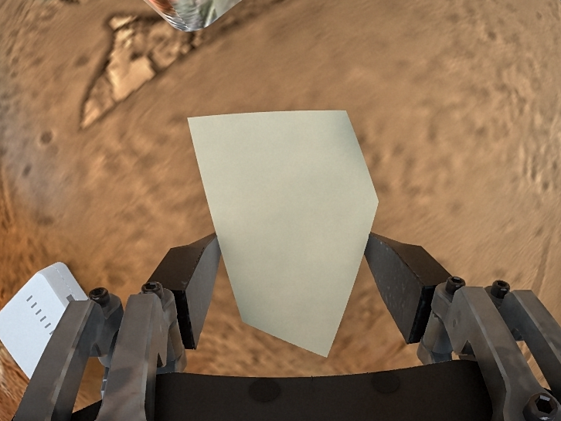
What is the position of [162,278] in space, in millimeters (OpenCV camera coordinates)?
(-32, 18, 77)

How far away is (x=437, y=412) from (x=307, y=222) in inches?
3.55

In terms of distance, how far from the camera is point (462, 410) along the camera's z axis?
0.111 ft

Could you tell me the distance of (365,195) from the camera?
0.12 m

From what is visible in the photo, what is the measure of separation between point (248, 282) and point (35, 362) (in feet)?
0.49

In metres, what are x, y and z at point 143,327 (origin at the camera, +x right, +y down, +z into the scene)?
(-0.023, 0.020, 0.045)

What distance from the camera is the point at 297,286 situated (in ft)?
0.41

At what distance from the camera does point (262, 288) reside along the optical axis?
0.12 meters

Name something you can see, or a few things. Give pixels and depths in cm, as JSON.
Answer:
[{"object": "pale grey-green plate", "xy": [294, 235], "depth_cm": 12.1}]

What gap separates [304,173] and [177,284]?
0.07 m

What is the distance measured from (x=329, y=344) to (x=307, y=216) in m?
0.06

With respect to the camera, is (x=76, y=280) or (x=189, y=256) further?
(x=76, y=280)

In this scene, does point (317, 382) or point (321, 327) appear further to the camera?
point (321, 327)

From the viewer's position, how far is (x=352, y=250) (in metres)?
0.12

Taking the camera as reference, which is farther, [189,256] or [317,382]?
[189,256]

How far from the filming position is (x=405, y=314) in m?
0.08

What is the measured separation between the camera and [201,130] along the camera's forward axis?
11.4cm

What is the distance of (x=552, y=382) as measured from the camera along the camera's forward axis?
31 millimetres
